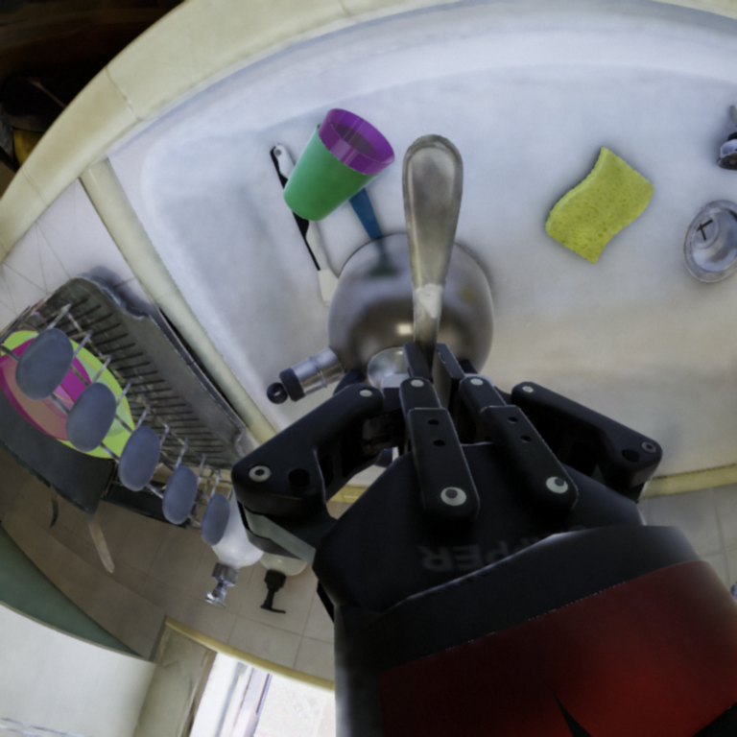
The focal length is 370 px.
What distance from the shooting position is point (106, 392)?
255mm

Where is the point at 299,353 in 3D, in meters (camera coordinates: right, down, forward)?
(-0.087, -0.019, 0.462)

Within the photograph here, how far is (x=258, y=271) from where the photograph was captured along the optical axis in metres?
0.385

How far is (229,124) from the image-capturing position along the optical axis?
23.1 centimetres

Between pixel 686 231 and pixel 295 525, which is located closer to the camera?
pixel 295 525

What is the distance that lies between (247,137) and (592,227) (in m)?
0.363

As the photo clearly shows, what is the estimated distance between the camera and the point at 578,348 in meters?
0.446

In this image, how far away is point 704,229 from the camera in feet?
1.077

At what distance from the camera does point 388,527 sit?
0.239 feet

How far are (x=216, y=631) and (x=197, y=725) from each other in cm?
16.5

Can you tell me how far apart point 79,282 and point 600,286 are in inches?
22.18

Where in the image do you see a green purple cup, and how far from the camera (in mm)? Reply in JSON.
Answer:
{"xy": [350, 142], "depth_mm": 326}

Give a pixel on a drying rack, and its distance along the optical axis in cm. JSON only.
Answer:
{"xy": [151, 369], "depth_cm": 33.7}

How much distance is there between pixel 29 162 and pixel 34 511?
102.3 cm

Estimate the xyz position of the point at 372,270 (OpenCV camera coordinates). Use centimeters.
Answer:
(0.4, -9.4, 34.2)

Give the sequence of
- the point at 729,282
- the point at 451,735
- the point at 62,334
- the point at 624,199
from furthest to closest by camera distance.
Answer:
the point at 729,282
the point at 624,199
the point at 62,334
the point at 451,735

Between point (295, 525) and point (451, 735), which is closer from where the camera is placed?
point (451, 735)

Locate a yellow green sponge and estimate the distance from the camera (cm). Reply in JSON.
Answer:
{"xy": [598, 218], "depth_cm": 30.6}

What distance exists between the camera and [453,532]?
2.71 inches

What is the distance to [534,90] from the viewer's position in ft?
0.827
